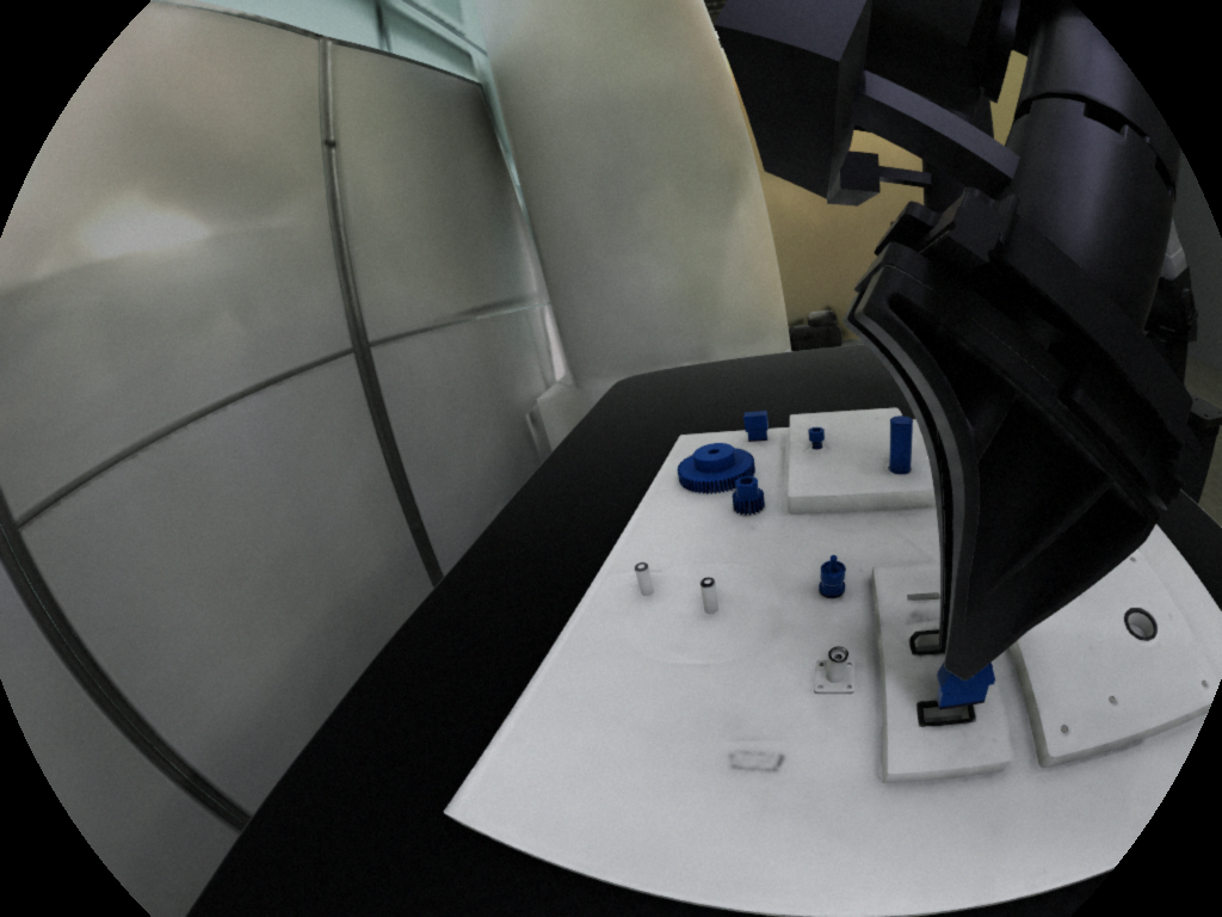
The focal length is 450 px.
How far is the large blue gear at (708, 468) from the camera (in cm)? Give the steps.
Physical span ≈ 6.0 cm
Edge pixels: (678, 473), (754, 462)
Apparent span = √((754 − 678)² + (473 − 462)²) = 77 px
Distance from the camera = focal length × physical span ÷ apparent span = 450 × 6.0 ÷ 77 = 35.1 cm
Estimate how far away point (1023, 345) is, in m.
0.061
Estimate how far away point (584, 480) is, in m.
0.420
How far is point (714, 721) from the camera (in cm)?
15.6
